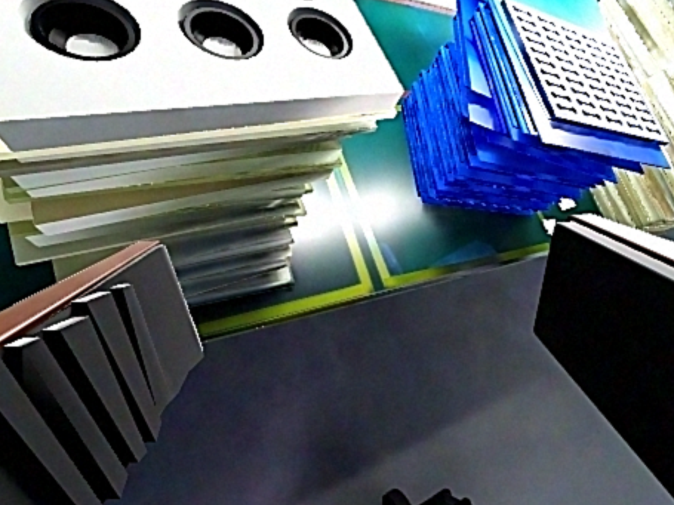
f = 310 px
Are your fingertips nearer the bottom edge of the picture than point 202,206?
Yes.

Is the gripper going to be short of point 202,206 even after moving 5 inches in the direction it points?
yes

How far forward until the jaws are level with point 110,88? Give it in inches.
4.7 inches ahead.

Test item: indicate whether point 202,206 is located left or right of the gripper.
Should be left.

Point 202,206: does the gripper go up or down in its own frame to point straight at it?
It's down.

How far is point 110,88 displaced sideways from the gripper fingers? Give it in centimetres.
Roughly 12.2 centimetres left.

